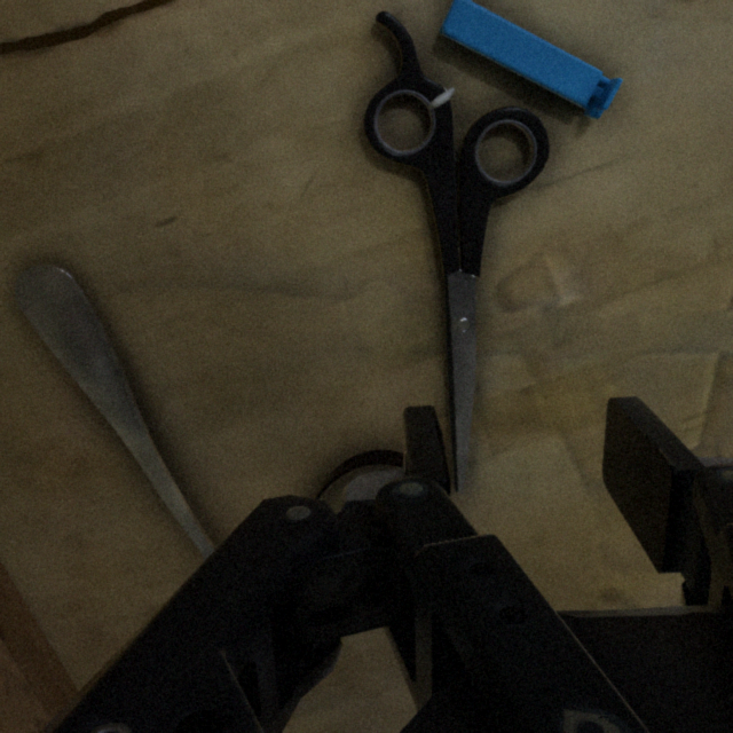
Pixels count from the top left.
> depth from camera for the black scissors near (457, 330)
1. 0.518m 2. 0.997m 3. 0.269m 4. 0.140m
3
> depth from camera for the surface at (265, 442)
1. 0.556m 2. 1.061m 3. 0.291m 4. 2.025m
3
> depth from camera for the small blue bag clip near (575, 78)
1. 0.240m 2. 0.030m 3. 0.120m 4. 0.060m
1
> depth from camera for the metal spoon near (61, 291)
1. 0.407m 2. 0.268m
2
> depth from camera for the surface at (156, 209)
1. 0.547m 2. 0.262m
2
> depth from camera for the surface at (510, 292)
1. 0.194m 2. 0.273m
2
